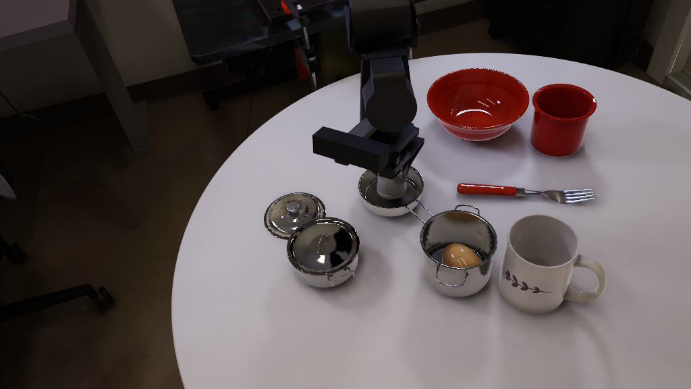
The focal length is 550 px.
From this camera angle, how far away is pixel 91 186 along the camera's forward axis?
6.651ft

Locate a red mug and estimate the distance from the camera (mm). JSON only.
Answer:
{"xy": [549, 122], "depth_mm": 823}

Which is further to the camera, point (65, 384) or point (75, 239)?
point (75, 239)

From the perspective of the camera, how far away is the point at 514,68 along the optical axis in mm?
1039

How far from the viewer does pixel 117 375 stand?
1.490 meters

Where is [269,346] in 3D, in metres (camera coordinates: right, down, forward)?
(-0.095, 0.191, 0.689)

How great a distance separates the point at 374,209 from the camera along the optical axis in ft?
2.662

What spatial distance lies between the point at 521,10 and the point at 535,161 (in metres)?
1.488

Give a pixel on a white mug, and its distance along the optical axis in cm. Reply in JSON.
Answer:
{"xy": [527, 270], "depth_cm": 63.0}

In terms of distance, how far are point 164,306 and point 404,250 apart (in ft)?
3.567

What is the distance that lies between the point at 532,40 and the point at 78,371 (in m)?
1.933

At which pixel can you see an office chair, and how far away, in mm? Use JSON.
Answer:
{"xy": [13, 308], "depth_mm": 1502}

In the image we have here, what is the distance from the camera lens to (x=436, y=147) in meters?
0.910

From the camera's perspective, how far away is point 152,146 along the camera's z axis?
2.153m

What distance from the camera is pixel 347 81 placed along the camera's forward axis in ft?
3.489

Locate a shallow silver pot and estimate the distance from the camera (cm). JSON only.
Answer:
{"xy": [345, 273], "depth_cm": 70.1}

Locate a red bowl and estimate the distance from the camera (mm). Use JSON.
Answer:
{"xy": [453, 98], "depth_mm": 963}

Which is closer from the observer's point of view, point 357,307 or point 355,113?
point 357,307

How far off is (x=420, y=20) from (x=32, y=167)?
173.6cm

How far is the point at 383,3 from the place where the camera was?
0.609 metres

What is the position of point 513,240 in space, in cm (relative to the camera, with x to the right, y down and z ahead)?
(21.2, 5.7, 68.8)

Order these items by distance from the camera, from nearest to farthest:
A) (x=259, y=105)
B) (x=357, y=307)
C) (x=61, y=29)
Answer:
(x=357, y=307) < (x=61, y=29) < (x=259, y=105)

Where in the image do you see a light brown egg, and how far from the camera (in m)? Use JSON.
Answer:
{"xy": [456, 248], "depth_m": 0.706}
